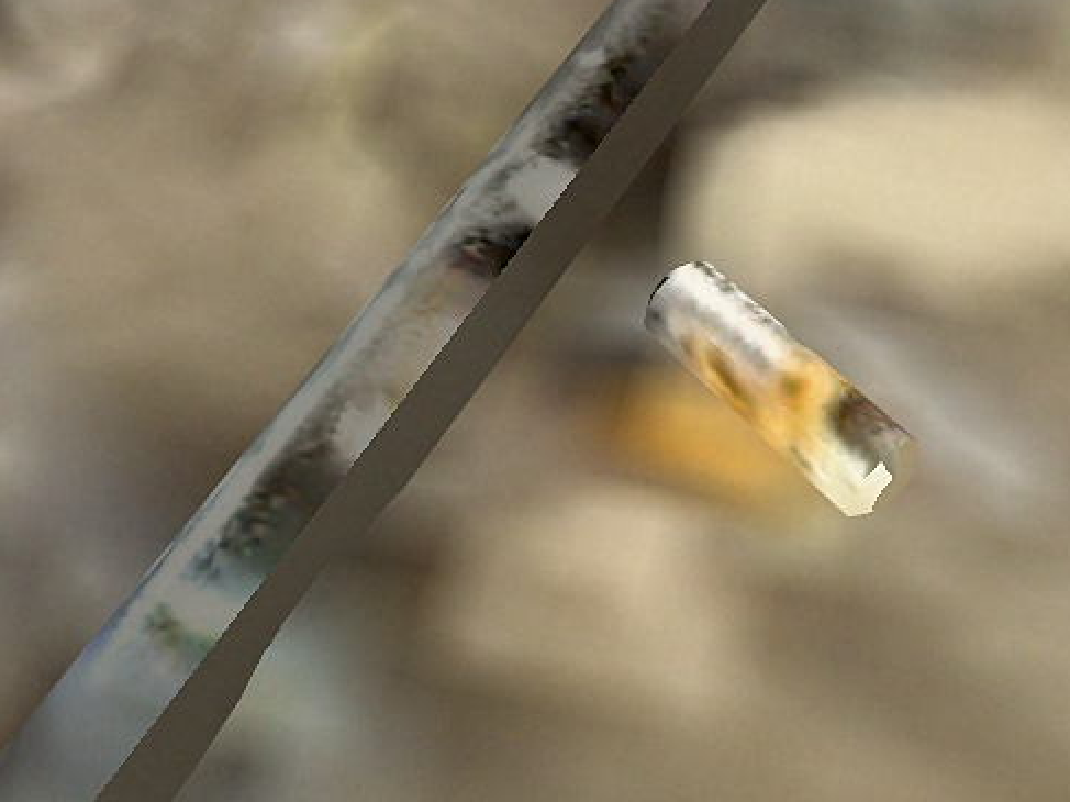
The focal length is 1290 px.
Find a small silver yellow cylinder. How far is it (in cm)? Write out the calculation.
Location: (796, 403)
Opposite edges: (661, 279), (898, 492)
Size in pixels = √((898 − 661)² + (492 − 279)²) = 319 px
Actual size ≈ 3.8 cm
Depth = focal length × actual size ÷ size in pixels = 1290 × 3.8 ÷ 319 = 15.4 cm
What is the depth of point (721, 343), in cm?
15.6
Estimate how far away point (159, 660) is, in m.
0.14
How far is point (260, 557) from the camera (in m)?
0.14
